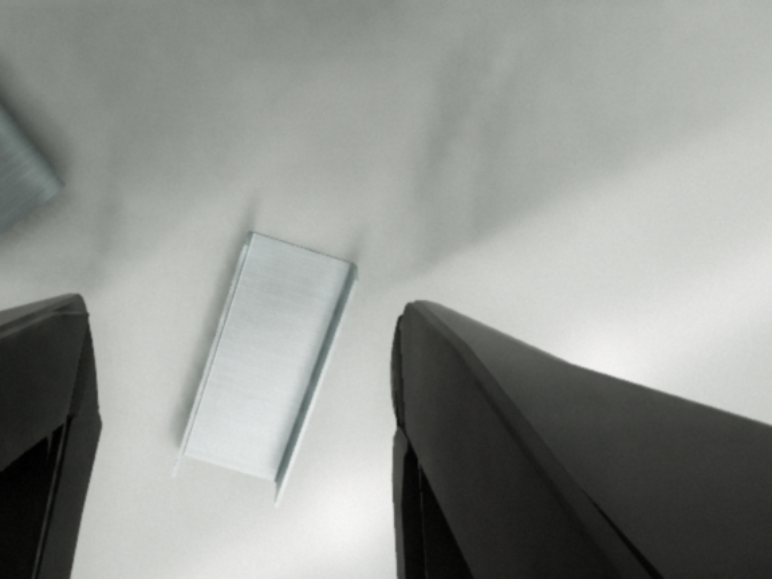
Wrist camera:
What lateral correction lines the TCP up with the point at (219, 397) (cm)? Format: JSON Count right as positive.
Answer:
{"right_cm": -0.4}
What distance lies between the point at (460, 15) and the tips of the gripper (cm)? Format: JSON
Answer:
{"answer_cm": 4.3}
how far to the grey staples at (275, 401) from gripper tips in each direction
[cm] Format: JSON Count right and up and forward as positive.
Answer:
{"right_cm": 0.2, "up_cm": -1.4, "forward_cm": 1.4}
